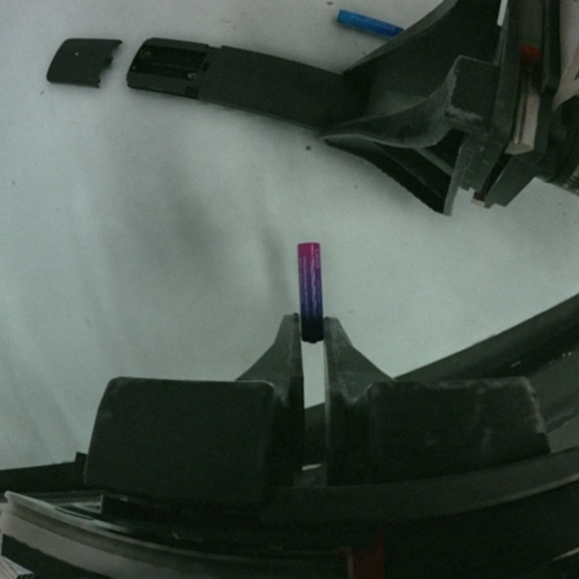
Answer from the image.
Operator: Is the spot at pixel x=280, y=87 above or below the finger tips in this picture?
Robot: Above.
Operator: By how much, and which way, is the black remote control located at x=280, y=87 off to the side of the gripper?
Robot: 0.016 m left.
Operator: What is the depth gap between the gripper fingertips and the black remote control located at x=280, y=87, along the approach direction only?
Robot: ~0.110 m.
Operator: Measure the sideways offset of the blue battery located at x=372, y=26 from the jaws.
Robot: 0.041 m right.
